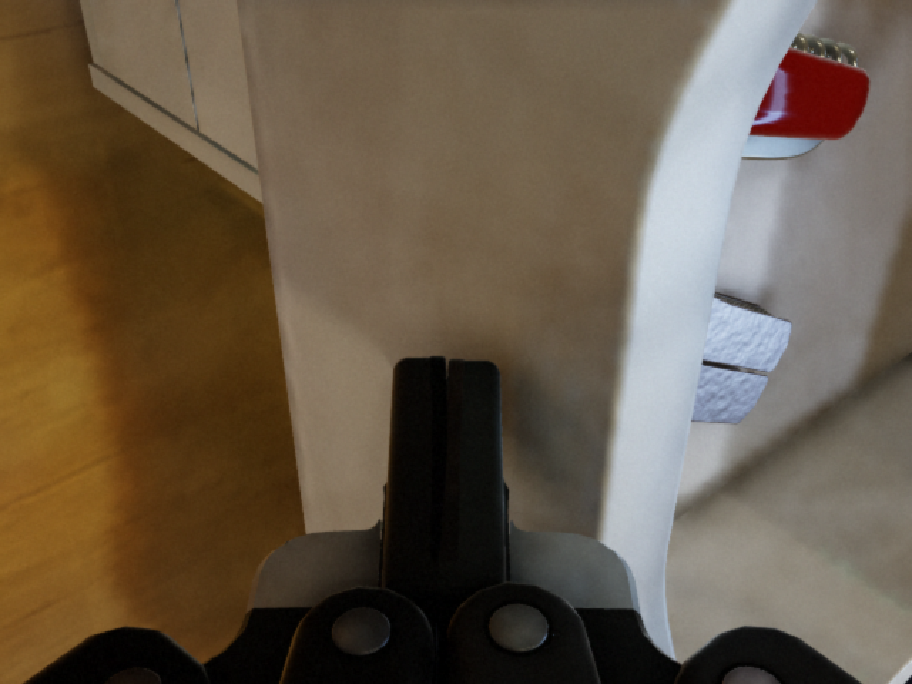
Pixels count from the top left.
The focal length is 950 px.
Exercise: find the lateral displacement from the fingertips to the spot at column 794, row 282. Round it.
4 in to the right.

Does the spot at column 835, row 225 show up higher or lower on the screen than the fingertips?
Higher.

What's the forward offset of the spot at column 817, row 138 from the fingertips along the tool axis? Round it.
4 in.

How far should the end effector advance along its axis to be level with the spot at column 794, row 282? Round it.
6 in.

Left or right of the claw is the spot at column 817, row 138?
Right.

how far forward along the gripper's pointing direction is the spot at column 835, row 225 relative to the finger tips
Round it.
6 in.

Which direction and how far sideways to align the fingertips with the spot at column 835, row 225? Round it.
4 in to the right.

